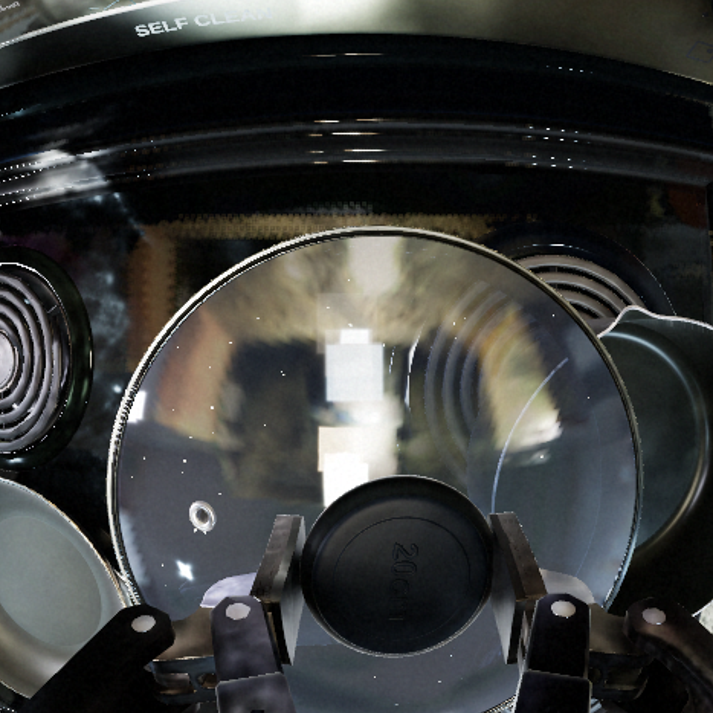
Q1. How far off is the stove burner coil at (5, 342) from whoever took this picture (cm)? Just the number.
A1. 34.9

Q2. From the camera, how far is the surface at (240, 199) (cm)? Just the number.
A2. 35.4

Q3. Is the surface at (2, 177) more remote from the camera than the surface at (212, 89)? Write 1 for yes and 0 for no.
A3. 1

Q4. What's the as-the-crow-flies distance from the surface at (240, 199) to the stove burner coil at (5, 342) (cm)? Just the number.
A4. 22.6

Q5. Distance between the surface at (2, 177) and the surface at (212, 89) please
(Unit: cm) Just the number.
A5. 22.2

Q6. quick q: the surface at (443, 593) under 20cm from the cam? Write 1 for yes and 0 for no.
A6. 1

